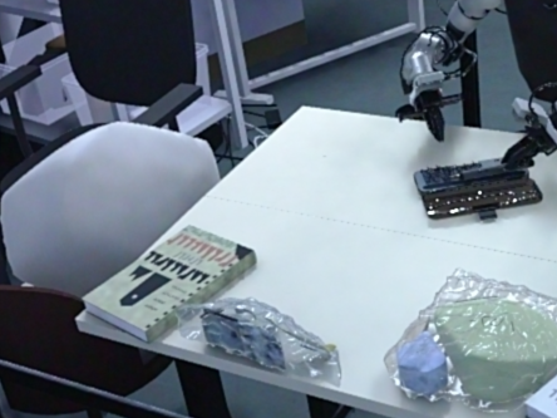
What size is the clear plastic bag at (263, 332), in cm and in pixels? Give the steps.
True span ≈ 26.7 cm
Edges: (180, 305), (338, 358)
Span in the image = √((338 − 180)² + (358 − 305)²) = 167 px
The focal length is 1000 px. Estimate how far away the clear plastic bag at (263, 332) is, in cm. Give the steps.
Distance from the camera = focal length × true span / span in the image = 1000 × 26.7 / 167 = 159.9 cm
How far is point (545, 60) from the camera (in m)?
1.981
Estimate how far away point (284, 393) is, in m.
2.613
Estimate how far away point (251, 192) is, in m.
1.965
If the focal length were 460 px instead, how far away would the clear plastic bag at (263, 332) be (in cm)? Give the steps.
Distance from the camera = focal length × true span / span in the image = 460 × 26.7 / 167 = 73.5 cm
